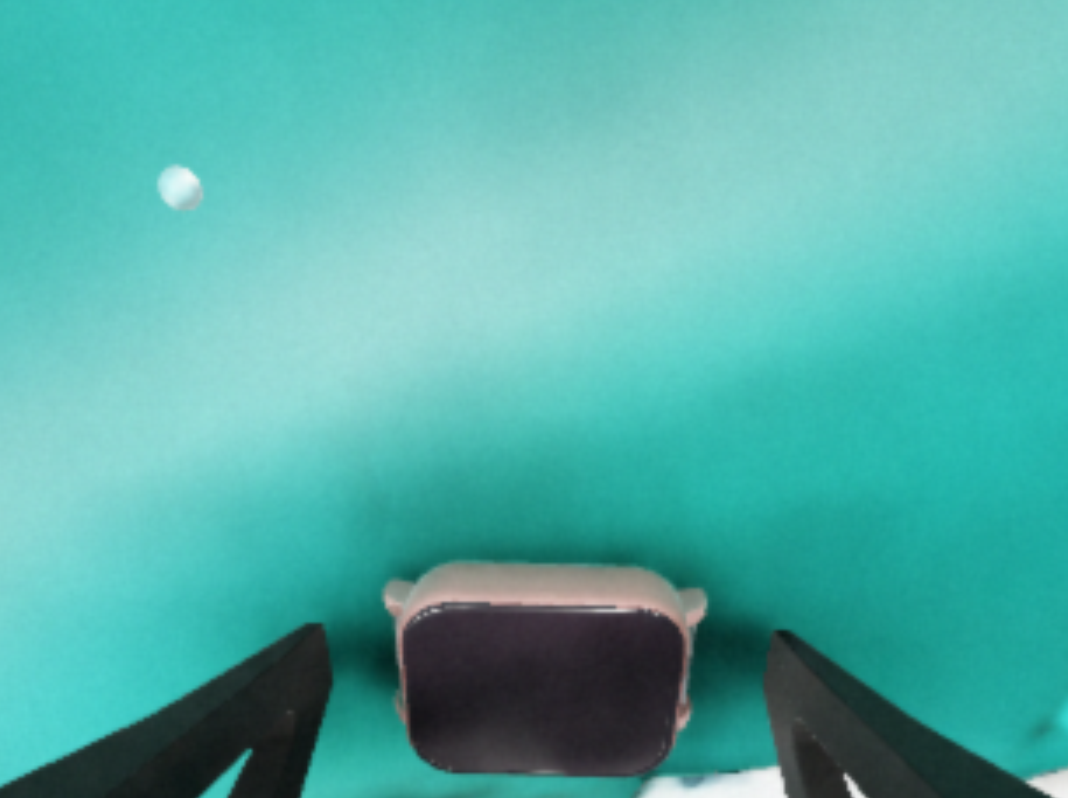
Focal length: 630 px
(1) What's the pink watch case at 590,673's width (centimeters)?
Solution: 4.6 cm
